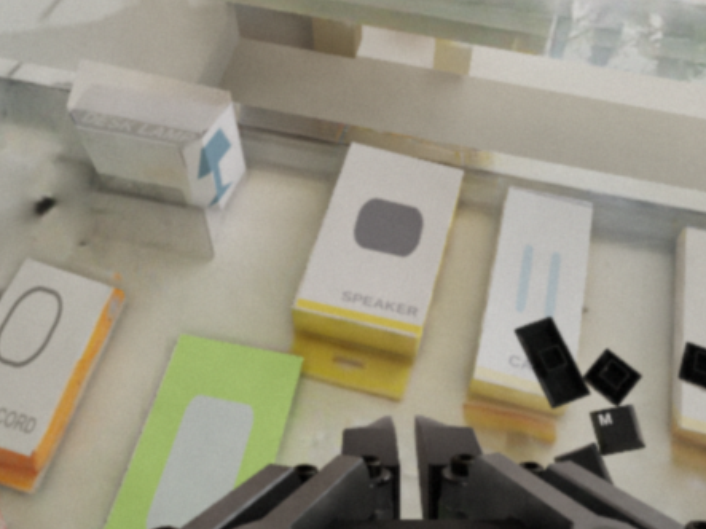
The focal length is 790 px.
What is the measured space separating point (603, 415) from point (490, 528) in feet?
0.661

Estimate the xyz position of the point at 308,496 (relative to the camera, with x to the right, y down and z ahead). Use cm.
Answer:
(-0.7, 3.8, 13.5)

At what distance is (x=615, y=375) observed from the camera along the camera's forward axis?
33.4 centimetres

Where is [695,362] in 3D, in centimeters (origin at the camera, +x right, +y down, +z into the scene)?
(14.3, 4.1, 32.9)

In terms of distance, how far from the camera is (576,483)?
0.140 meters

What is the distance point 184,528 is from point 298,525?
1.7cm

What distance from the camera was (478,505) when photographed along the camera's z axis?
15.2 centimetres

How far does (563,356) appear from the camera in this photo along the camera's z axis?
0.331 meters

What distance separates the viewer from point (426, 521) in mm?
140

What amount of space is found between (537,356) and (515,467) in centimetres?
19.4

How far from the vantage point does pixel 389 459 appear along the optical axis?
0.571 feet

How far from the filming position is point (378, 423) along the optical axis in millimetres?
209

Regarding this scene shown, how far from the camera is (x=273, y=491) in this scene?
0.461ft
